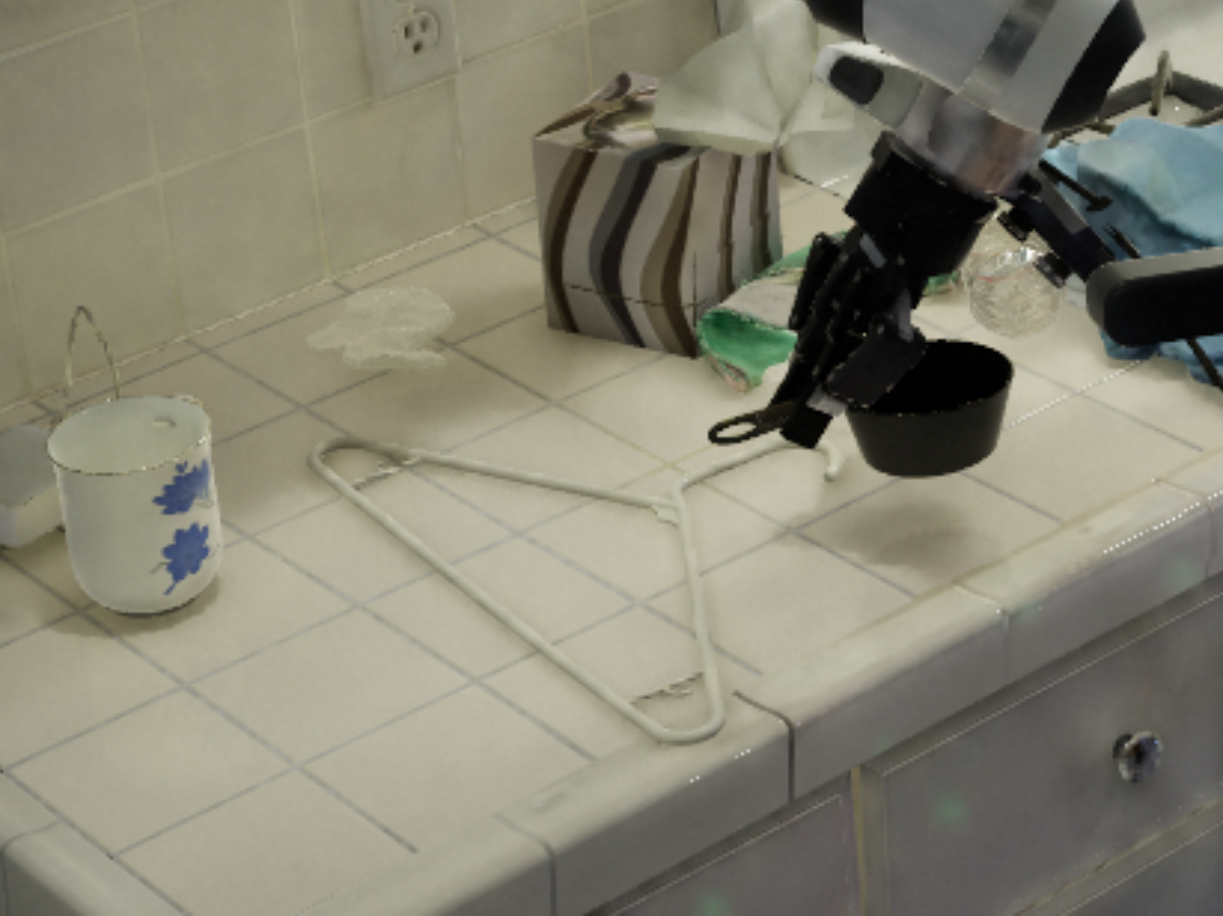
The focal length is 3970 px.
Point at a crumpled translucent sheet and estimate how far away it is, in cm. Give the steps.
Pixel: (388, 313)
Endpoints: (324, 330), (446, 330)
Apparent size = 446 − 324 = 122 px
Physical size ≈ 7.8 cm
Depth = focal length × physical size / apparent size = 3970 × 7.8 / 122 = 253.8 cm
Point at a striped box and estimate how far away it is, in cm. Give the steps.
Pixel: (599, 165)
Endpoints: (647, 74), (669, 353)
Apparent size = √((669 − 647)² + (353 − 74)²) = 280 px
Physical size ≈ 18.3 cm
Depth = focal length × physical size / apparent size = 3970 × 18.3 / 280 = 259.5 cm
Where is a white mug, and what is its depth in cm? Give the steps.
Pixel: (147, 483)
Endpoints: (124, 398), (146, 618)
Apparent size = √((146 − 124)² + (618 − 398)²) = 221 px
Physical size ≈ 12.4 cm
Depth = focal length × physical size / apparent size = 3970 × 12.4 / 221 = 222.8 cm
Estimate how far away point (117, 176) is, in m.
2.441
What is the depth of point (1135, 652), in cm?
224.6
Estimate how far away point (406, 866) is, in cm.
196.4
